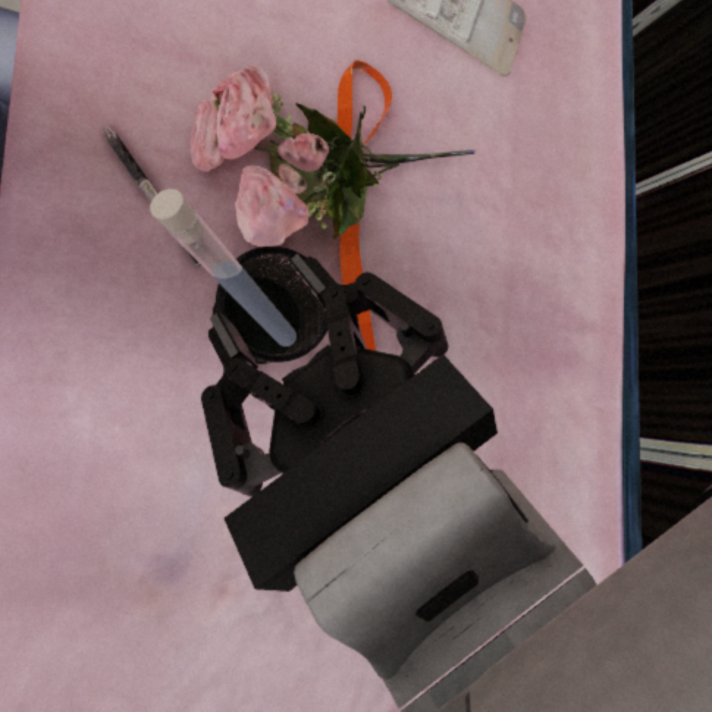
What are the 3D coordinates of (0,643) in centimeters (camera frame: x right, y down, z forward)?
(-27.4, 22.2, 38.3)

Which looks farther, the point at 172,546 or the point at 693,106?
the point at 693,106

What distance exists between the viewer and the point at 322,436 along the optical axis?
0.24m

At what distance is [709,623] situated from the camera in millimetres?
74

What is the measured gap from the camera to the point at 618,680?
0.08 metres

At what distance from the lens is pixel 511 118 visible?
0.59 metres

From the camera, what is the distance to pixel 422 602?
0.473 feet

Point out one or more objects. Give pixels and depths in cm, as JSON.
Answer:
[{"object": "blue-grey tube", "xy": [253, 295], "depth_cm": 36.9}, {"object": "pen", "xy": [151, 193], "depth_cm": 43.6}, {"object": "orange lanyard", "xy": [385, 87], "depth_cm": 52.8}, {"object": "pink flower bouquet", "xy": [332, 159], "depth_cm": 45.6}]

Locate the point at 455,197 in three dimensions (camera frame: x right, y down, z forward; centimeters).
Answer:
(11.3, -18.0, 55.4)

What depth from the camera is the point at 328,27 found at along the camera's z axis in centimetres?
51.5

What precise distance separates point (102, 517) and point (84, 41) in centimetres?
41.6

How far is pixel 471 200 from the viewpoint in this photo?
56.1 centimetres

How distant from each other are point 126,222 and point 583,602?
0.45 metres

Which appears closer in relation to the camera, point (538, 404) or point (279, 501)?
point (279, 501)

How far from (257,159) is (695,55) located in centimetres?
100.7

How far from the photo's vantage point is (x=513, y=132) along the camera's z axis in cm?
58.8

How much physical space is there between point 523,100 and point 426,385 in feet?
1.88

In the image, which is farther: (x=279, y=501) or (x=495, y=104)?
(x=495, y=104)
